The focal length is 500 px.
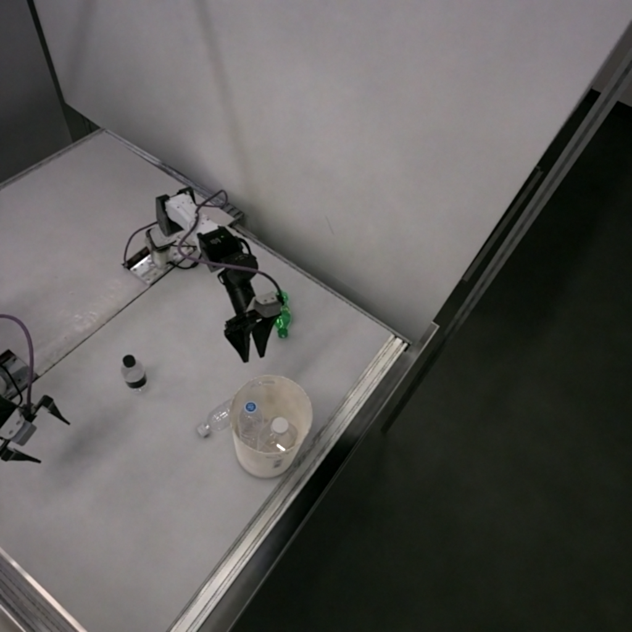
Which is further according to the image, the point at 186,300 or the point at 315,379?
the point at 186,300

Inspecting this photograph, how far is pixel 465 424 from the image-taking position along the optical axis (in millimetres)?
2301

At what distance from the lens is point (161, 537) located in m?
1.192

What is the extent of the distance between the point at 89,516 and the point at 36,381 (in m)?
0.410

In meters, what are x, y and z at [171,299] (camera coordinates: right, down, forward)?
(-0.455, -0.052, 1.568)

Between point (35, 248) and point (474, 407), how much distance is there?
1.933m

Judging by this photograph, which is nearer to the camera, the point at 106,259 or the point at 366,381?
the point at 366,381

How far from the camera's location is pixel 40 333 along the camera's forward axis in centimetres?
143.8

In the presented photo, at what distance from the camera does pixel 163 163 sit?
191.5 centimetres

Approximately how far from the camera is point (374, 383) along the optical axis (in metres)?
1.525

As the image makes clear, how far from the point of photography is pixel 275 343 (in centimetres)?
152.9

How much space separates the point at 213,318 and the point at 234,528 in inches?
24.38

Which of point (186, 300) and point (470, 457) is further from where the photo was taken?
point (470, 457)

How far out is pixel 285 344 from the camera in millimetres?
1533

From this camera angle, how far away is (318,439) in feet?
4.605

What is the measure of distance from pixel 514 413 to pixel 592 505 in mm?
488

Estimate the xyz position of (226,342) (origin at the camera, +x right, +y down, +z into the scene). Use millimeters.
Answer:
(-273, 80, 1509)
